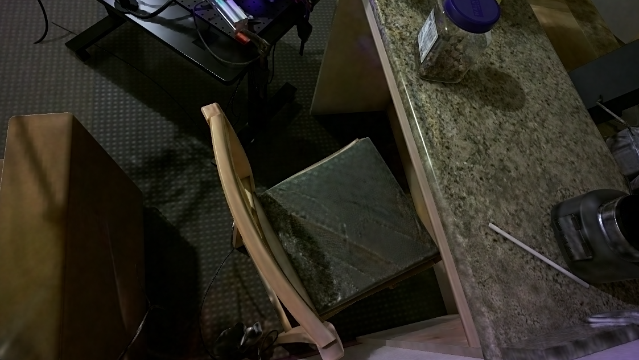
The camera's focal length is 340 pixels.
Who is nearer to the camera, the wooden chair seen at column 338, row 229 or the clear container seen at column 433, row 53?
clear container

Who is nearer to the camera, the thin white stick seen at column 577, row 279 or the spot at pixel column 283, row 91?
thin white stick seen at column 577, row 279

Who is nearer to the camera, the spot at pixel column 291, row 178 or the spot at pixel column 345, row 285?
spot at pixel column 345, row 285

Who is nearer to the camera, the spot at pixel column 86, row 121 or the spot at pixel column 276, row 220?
spot at pixel column 276, row 220

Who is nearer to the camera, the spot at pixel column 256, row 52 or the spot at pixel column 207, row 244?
spot at pixel column 256, row 52

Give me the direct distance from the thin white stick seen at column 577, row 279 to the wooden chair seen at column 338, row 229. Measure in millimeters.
552

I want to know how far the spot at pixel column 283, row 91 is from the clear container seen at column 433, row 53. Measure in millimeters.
1151

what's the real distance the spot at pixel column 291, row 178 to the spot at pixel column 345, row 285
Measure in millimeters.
363

